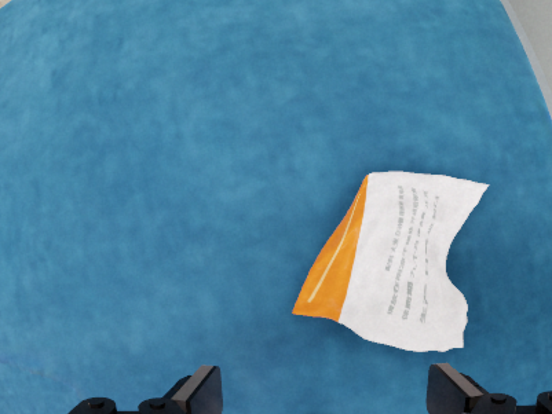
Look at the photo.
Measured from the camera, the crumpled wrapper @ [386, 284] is 6.4 inches away.
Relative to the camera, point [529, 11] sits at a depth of 37.3 inches.
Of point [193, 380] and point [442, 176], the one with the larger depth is point [442, 176].
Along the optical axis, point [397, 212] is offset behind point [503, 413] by 4.1 inches.
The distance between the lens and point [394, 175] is 7.5 inches.
